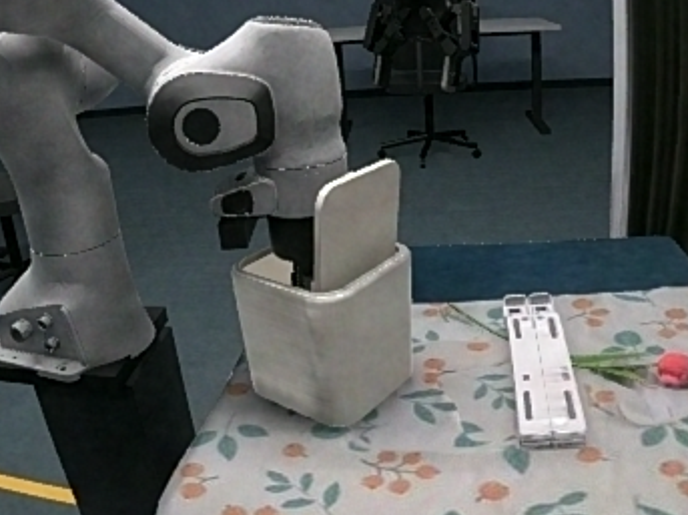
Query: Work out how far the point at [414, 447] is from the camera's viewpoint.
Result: The camera depth at the point at [414, 447] is 611 mm.
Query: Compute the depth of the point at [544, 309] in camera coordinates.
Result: Relative to the camera, the point at [544, 309] sits at a depth of 777 mm.
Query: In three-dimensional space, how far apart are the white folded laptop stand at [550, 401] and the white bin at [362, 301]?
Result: The real-world distance between the white folded laptop stand at [550, 401] and the white bin at [362, 301] is approximately 209 mm.
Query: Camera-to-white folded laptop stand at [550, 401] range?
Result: The camera is separated from the white folded laptop stand at [550, 401] by 623 mm.
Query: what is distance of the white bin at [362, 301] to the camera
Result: Seen from the camera, the white bin at [362, 301] lies at a depth of 607 mm.
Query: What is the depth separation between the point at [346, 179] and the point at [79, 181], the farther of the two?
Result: Along the optical axis, the point at [79, 181] is offset behind the point at [346, 179] by 101 mm.
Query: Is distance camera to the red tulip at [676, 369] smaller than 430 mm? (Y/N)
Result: N
